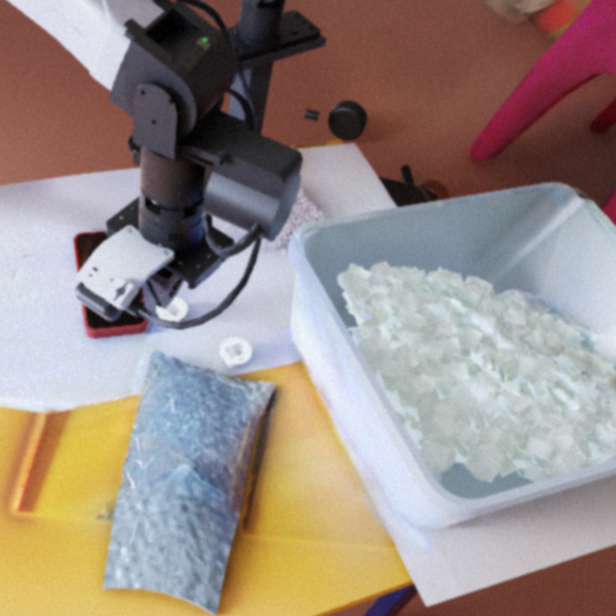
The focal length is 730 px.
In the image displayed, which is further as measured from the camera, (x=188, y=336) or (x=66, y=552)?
(x=188, y=336)

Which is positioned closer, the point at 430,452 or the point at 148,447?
the point at 430,452

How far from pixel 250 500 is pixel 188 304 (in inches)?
9.03

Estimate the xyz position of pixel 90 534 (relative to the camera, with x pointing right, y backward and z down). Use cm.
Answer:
(-18.3, -59.0, 19.0)

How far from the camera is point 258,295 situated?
2.603 ft

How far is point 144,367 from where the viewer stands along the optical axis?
0.705 meters

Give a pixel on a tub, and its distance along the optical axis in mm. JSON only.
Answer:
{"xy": [556, 384], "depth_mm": 695}

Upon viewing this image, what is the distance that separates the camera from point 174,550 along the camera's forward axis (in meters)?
0.577

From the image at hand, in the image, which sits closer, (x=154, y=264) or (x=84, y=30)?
(x=84, y=30)

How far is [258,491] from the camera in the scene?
647 millimetres

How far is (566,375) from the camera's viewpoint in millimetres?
694

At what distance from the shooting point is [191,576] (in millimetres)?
570

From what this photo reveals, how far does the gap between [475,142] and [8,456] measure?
1473 millimetres

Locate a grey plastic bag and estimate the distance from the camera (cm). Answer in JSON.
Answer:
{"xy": [191, 476], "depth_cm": 61.7}

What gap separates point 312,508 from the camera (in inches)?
25.46

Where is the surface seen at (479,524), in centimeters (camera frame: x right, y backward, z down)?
(15.4, -66.7, 19.6)

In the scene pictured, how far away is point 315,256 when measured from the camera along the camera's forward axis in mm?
707

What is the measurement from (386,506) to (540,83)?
1282 millimetres

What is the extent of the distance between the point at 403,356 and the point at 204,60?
0.966 ft
